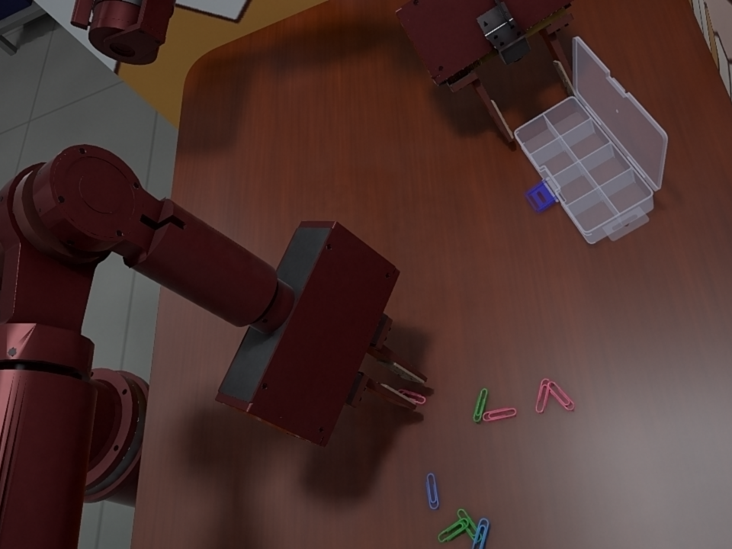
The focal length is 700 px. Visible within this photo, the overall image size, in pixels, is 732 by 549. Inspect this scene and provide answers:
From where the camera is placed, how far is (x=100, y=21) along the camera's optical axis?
2.213 ft

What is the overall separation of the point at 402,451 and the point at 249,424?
0.158 meters

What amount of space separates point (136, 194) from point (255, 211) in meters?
0.368

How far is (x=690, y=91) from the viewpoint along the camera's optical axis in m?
0.608

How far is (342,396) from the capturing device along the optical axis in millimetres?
499

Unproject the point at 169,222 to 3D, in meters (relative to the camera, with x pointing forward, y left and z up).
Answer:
(0.415, 0.115, 0.031)

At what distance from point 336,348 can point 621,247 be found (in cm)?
25.6

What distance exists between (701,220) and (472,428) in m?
0.248

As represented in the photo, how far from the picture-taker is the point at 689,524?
0.461 metres

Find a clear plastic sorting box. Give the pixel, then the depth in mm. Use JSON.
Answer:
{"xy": [604, 178], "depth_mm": 604}

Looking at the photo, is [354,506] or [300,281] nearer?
[300,281]

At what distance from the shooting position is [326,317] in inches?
19.11

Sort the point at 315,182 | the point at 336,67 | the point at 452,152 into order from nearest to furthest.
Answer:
the point at 452,152 < the point at 315,182 < the point at 336,67

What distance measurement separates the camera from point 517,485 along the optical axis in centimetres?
52.2

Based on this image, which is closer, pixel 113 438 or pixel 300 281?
pixel 300 281

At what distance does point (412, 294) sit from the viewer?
2.096 ft

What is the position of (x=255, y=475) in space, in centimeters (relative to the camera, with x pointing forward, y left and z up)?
(62.6, 9.8, -17.8)

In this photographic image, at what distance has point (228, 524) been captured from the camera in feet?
2.019
